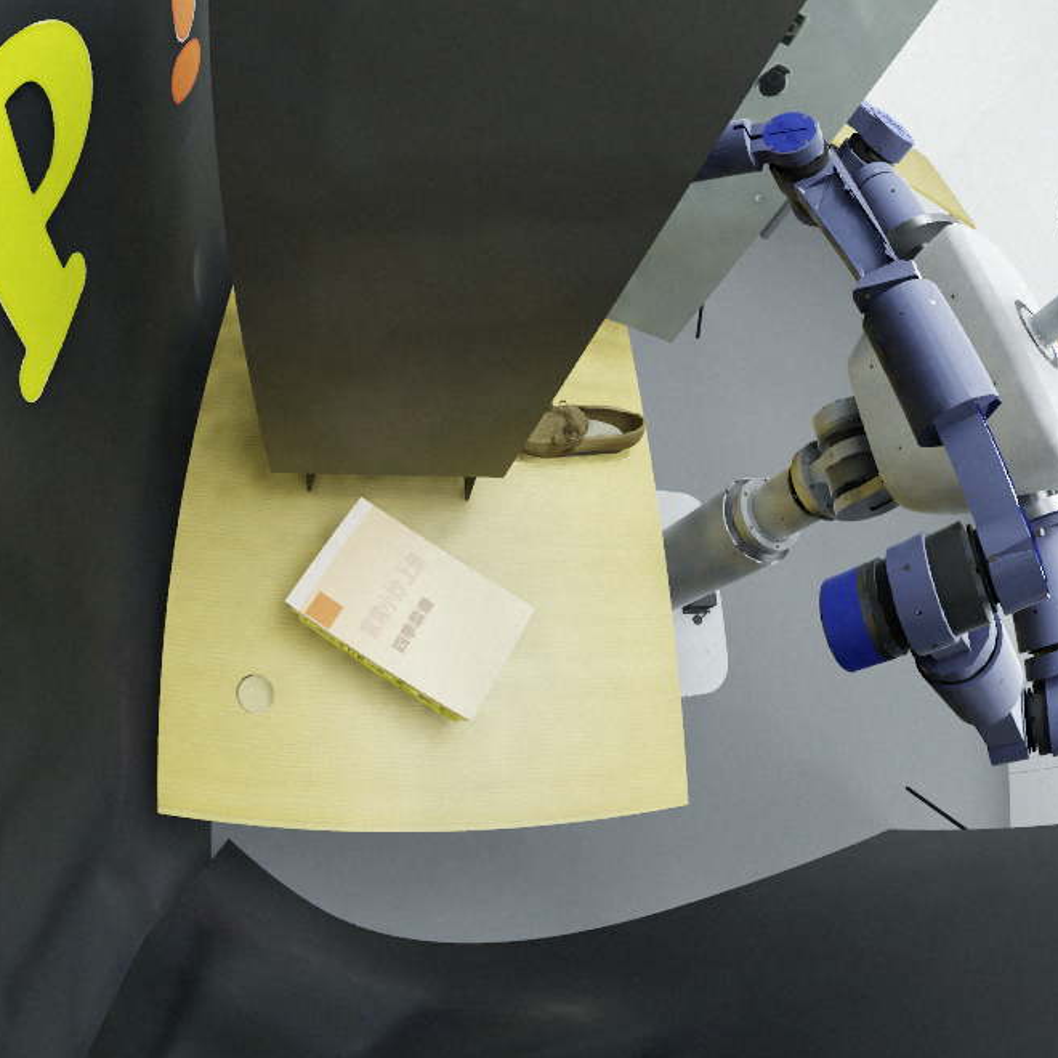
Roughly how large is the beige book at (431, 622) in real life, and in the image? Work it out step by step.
True size ≈ 26.7 cm
Opposite edges: (320, 551), (501, 667)
Size in the image = √((501 - 320)² + (667 - 551)²) = 215 px
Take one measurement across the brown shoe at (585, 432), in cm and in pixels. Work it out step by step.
True size ≈ 8.4 cm
Opposite edges: (585, 405), (585, 455)
Size in the image = 455 - 405 = 50 px
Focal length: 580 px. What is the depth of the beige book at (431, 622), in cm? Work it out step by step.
Depth = focal length · true size / size in the image = 580 · 26.7 / 215 = 72.0 cm
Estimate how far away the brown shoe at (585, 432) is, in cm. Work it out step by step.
Depth = focal length · true size / size in the image = 580 · 8.4 / 50 = 97.4 cm
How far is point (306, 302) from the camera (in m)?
0.442
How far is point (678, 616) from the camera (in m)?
1.385
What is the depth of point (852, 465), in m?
0.691
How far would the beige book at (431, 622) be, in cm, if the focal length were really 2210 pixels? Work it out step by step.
Depth = focal length · true size / size in the image = 2210 · 26.7 / 215 = 274.5 cm
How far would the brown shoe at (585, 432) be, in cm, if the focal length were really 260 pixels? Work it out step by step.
Depth = focal length · true size / size in the image = 260 · 8.4 / 50 = 43.7 cm
